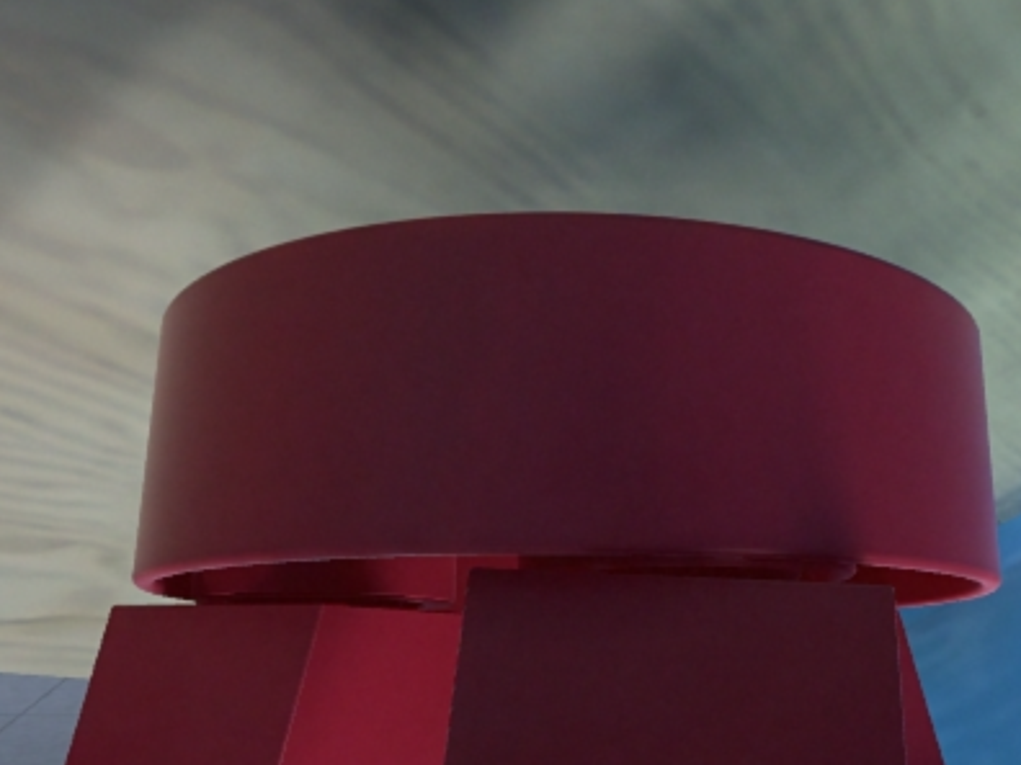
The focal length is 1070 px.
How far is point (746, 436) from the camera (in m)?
0.09
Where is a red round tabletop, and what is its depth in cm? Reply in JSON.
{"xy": [700, 387], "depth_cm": 9.0}
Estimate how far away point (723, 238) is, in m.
0.09
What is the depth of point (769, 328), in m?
0.09
